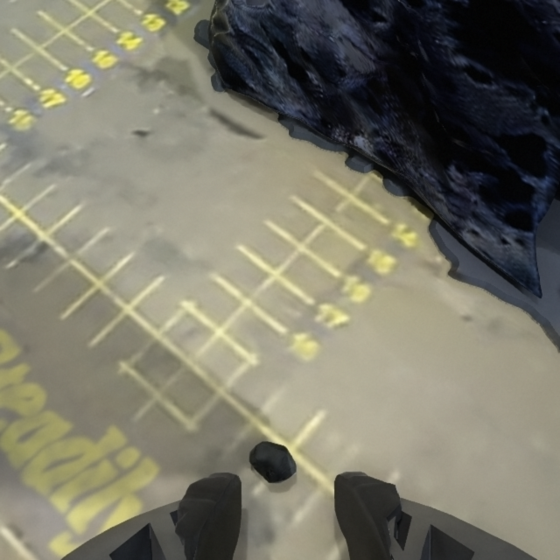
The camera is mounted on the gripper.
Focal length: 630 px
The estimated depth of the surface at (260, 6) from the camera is 6.1 in.
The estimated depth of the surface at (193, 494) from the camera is 3.9 in.
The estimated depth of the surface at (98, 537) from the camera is 3.4 in.
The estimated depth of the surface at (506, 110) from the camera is 5.3 in.
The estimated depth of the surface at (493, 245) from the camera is 5.9 in.
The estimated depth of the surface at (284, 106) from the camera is 6.6 in.
